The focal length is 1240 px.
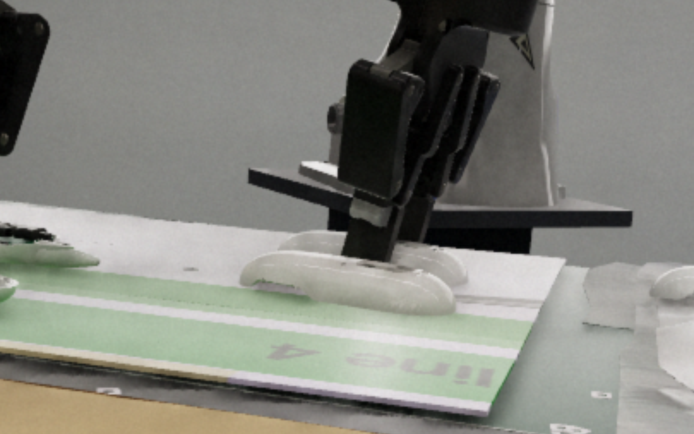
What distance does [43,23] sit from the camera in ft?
1.66

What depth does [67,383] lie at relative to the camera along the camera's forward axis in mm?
380

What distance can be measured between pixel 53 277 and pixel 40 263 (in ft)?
0.07

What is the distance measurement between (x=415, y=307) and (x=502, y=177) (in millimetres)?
361

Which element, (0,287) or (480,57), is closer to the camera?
(0,287)

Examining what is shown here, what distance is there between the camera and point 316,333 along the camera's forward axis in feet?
1.50

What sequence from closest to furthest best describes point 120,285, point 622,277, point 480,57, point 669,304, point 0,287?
point 0,287 → point 120,285 → point 669,304 → point 480,57 → point 622,277

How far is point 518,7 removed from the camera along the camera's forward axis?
21.68 inches

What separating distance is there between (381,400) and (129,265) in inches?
9.38

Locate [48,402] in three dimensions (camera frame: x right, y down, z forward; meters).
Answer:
(-0.082, 0.051, 0.343)

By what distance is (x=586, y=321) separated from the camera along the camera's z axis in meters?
0.53

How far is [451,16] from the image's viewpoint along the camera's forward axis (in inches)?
21.35

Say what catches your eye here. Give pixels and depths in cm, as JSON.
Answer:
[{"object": "electronic assembly", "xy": [40, 242], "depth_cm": 55.4}, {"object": "white plastic housing", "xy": [340, 283], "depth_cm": 51.8}, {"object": "grey sheet", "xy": [610, 289], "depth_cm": 62.5}]

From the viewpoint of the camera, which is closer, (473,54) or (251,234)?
(473,54)

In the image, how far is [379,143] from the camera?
536mm

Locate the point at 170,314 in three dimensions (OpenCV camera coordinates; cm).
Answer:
(-6.7, 3.7, 47.3)

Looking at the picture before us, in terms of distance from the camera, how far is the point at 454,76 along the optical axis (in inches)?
22.13

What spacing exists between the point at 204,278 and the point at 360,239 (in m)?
0.08
